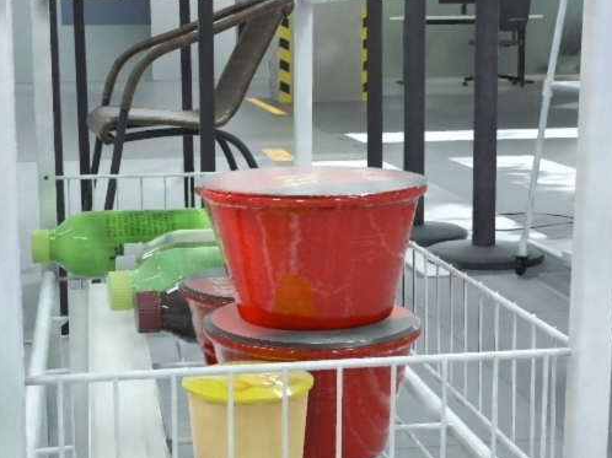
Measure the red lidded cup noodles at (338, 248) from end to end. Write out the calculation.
Actual size: about 9.8 cm
Opposite edges: (221, 248), (406, 248)
Apparent size = 406 - 221 = 185 px
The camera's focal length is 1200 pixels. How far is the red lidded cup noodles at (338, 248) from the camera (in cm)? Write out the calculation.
Depth = focal length * actual size / apparent size = 1200 * 9.8 / 185 = 63.6 cm
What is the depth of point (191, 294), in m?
0.773
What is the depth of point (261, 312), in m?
0.629
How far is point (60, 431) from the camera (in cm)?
48.9
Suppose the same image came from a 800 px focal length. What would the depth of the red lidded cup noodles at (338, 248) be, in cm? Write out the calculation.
Depth = focal length * actual size / apparent size = 800 * 9.8 / 185 = 42.4 cm
